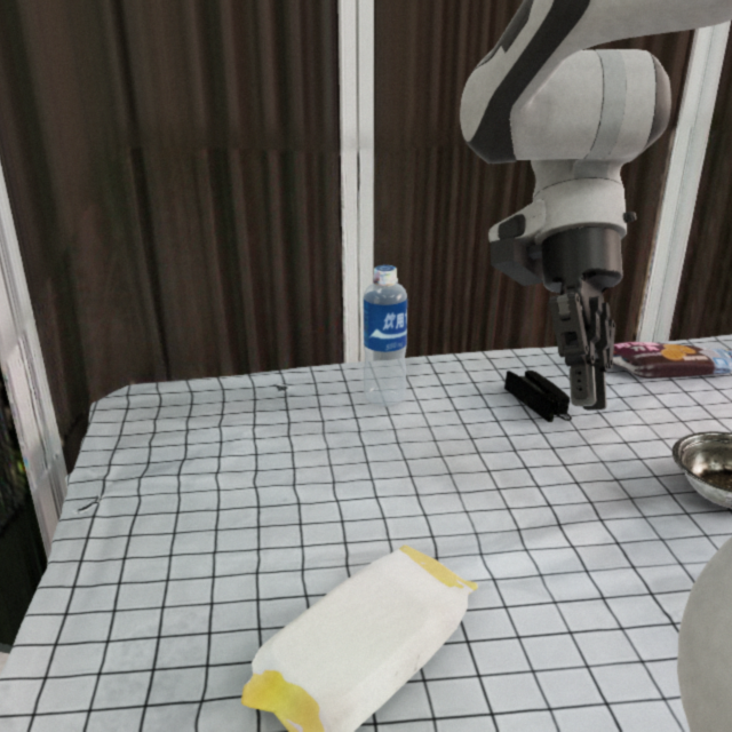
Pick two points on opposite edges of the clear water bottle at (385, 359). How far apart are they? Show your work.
True span ~ 17.9 cm
Opposite edges: (385, 285), (385, 406)
Span in the image = 406 - 285 = 121 px
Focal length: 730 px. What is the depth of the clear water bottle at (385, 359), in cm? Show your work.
Depth = focal length * true span / span in the image = 730 * 17.9 / 121 = 108.0 cm
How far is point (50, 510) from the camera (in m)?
1.205
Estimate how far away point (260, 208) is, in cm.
111.8
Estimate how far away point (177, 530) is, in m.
0.835
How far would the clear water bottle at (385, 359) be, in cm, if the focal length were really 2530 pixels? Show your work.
Depth = focal length * true span / span in the image = 2530 * 17.9 / 121 = 374.3 cm
